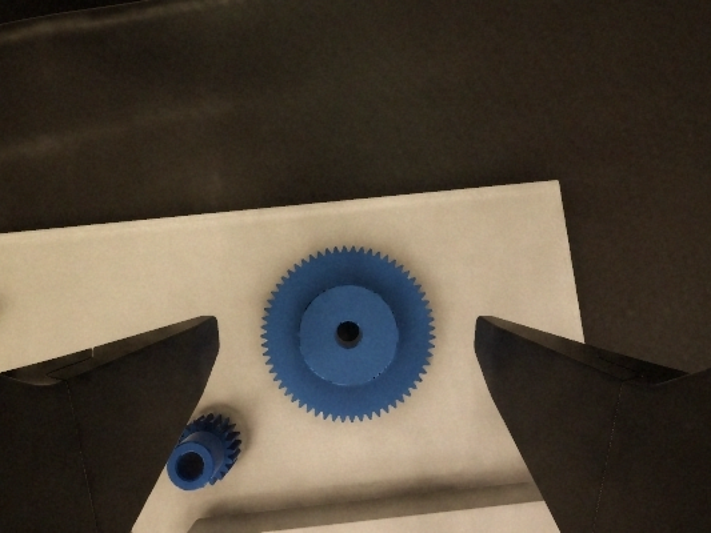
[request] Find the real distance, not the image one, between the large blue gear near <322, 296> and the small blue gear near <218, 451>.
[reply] That's roughly 6.2 cm.
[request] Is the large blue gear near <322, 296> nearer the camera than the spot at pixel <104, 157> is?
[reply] Yep
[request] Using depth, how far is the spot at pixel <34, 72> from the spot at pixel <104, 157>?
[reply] They're about 4.8 cm apart.
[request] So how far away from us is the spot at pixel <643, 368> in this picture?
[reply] Depth: 6.4 cm.
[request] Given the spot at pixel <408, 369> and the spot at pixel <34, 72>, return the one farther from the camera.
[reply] The spot at pixel <34, 72>, I'd say.
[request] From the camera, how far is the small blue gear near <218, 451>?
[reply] It's about 12.8 cm away.
